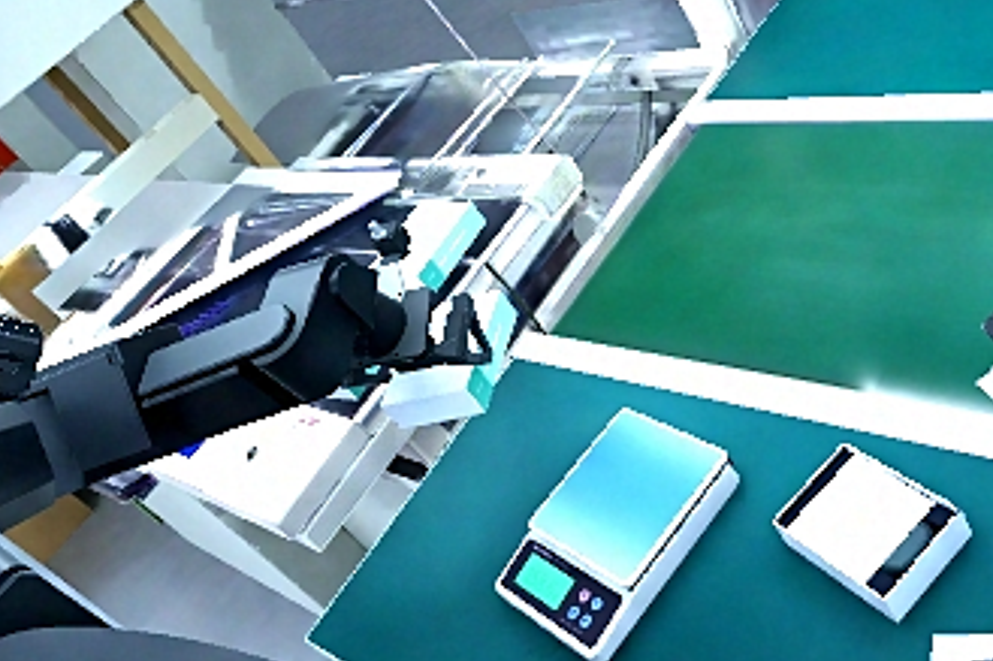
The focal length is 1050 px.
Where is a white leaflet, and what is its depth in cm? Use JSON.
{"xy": [858, 508], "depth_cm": 84.0}
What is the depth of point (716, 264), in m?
1.200
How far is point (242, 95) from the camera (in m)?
2.242
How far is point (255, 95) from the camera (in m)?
2.262
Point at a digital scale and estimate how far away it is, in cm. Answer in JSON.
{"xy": [617, 490], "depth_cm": 95.9}
